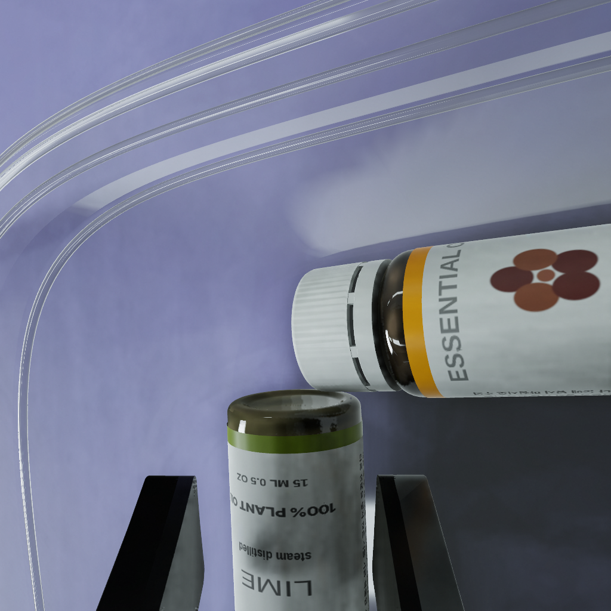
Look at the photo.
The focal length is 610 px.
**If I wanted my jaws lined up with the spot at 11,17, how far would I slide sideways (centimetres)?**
left by 7.2 cm

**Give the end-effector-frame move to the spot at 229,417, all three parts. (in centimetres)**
left by 1.0 cm / up by 1.2 cm / forward by 1.1 cm

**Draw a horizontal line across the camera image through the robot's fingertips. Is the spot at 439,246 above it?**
yes

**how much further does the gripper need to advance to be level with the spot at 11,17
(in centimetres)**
~9.4 cm

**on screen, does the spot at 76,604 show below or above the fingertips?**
below

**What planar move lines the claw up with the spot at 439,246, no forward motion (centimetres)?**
right by 2.3 cm / up by 4.3 cm

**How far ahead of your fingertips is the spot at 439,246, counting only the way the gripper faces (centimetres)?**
~1.1 cm

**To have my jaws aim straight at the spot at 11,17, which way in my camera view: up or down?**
up

